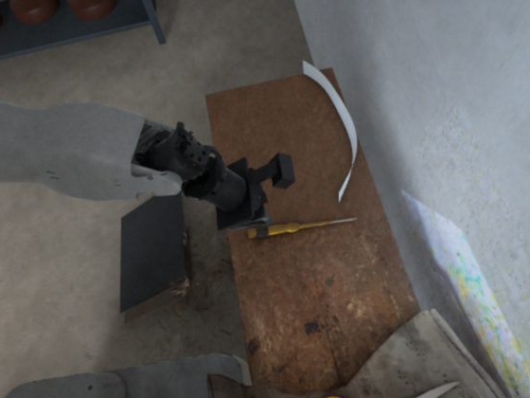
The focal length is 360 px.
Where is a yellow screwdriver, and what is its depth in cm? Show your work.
Position in the image: (290, 228)
Opposite edges: (248, 233), (356, 218)
Size in pixels = √((356 − 248)² + (233 − 218)²) = 109 px
True size ≈ 21.0 cm
Depth = focal length × true size / size in pixels = 360 × 21.0 / 109 = 69.4 cm
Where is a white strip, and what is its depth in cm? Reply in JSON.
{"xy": [318, 75], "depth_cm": 79.9}
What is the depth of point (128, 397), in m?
0.814
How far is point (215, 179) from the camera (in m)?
0.481
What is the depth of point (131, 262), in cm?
119.5
